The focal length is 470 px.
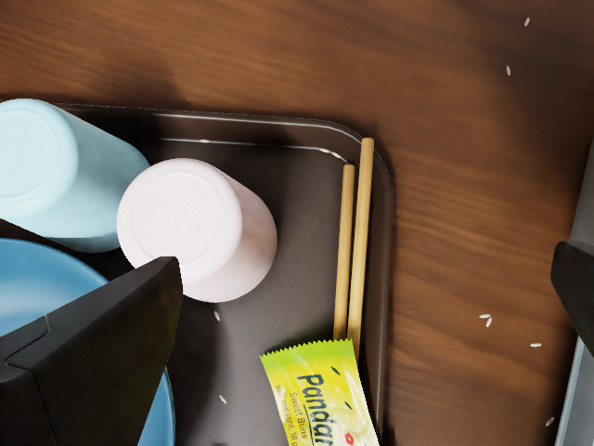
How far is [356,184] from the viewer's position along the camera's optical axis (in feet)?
0.970

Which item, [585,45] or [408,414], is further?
[585,45]

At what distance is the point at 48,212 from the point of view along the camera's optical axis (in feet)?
0.722

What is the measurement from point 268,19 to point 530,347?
0.876ft

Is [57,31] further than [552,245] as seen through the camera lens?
Yes

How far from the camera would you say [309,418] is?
0.269m

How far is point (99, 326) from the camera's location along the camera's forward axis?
74mm

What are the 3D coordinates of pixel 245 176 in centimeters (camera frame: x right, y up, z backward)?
(-3.3, 3.0, -29.9)

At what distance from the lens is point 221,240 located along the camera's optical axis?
20.6 centimetres

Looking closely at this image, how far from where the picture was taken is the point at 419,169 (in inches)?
11.83

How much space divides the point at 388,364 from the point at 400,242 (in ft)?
0.242

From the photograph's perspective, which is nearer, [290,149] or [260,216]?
[260,216]

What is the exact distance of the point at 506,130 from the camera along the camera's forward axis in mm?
302

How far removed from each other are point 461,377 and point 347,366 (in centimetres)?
7.5

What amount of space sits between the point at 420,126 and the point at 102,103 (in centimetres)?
21.1

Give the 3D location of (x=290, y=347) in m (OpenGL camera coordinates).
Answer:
(-0.004, -0.074, -0.282)

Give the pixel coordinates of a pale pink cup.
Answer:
[211,255]

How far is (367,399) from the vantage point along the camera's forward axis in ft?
0.877
